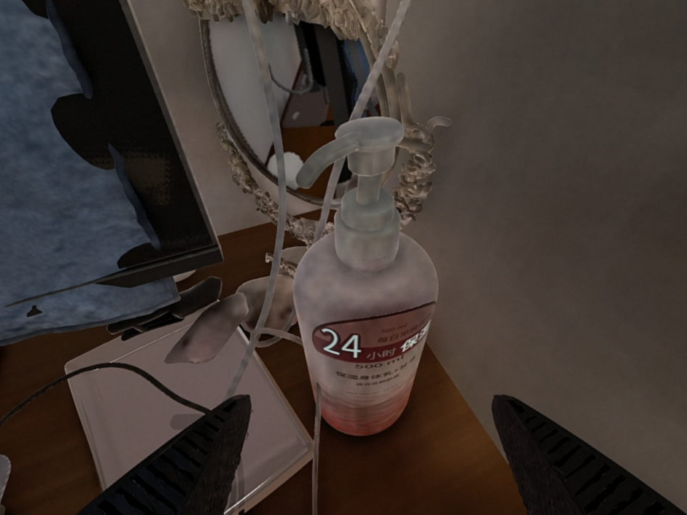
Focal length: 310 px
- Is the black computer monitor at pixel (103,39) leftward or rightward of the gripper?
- Left
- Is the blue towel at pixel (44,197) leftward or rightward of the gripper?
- Left
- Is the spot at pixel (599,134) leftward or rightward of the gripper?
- Right
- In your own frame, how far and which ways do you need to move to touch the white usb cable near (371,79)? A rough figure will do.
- Right 0 inches, then up 4 inches, then forward 2 inches
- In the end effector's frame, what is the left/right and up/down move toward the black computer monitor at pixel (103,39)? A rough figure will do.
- Left 4 inches, then up 4 inches
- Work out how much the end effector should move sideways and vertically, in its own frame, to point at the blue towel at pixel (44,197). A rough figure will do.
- Left 5 inches, then up 2 inches
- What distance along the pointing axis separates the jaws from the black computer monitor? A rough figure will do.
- 2 inches
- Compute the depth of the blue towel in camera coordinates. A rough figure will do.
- 5 inches
